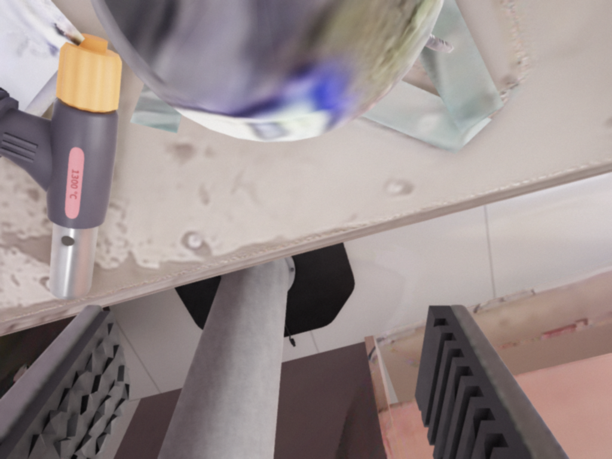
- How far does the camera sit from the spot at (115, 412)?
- It's 8.0 centimeters away.
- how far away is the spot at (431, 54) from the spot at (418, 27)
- Approximately 13.6 centimeters.
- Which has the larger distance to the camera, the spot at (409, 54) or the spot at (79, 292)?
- That would be the spot at (79, 292).
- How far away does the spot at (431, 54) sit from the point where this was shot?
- 19.2 centimeters or so.
